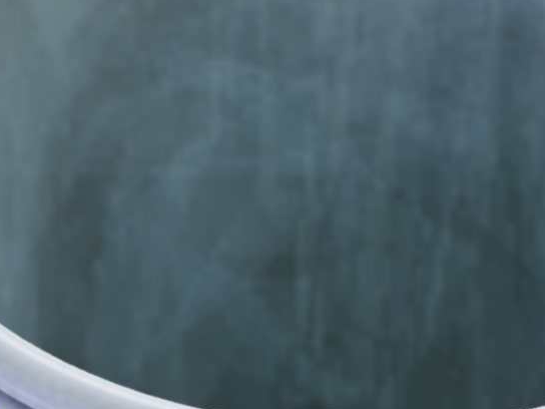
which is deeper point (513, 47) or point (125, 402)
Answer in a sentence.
Seen from the camera, of point (513, 47) and point (125, 402) the further one is point (513, 47).
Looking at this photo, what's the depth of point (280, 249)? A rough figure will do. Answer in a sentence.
Looking through the camera, point (280, 249) is about 17cm away.
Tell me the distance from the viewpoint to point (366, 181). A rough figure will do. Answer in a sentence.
From the lens, point (366, 181) is about 16cm away.
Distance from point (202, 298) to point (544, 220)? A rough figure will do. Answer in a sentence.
The distance of point (544, 220) from point (202, 298) is about 6cm.
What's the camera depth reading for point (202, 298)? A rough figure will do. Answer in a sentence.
From where the picture was taken, point (202, 298) is about 17cm away.
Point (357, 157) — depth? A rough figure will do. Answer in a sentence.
In camera coordinates, point (357, 157) has a depth of 16cm.
